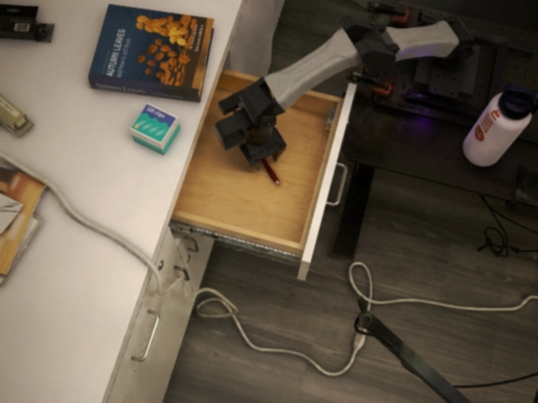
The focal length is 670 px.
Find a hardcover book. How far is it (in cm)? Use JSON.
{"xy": [153, 61], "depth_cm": 144.5}
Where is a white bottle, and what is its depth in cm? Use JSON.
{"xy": [482, 142], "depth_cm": 146.2}
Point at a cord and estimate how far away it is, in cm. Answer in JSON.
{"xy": [359, 340], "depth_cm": 212.8}
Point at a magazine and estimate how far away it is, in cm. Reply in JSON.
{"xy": [18, 191], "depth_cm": 135.5}
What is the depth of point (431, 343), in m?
2.154
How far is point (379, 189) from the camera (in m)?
2.339
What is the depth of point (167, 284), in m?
1.566
